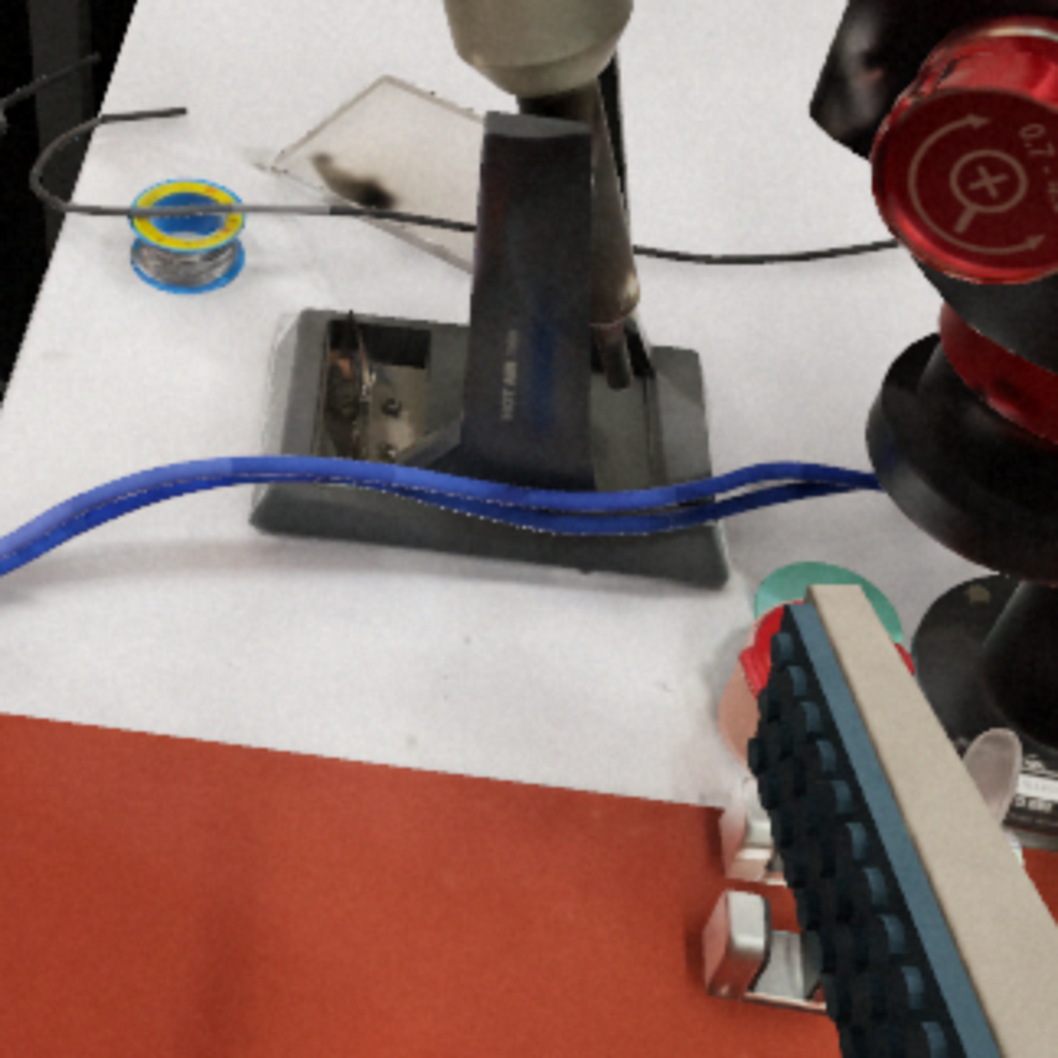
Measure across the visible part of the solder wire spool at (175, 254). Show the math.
Actual size ≈ 4.0 cm
Opposite edges: (130, 254), (244, 254)
Size in the image = 244 - 130 = 114 px
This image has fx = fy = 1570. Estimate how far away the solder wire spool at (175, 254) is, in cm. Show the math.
Depth = focal length × actual size / size in the image = 1570 × 4.0 / 114 = 55.1 cm
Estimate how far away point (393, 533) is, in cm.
46.1
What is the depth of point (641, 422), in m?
0.480
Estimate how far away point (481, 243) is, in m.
0.389
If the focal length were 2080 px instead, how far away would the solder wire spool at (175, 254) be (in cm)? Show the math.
Depth = focal length × actual size / size in the image = 2080 × 4.0 / 114 = 73.0 cm
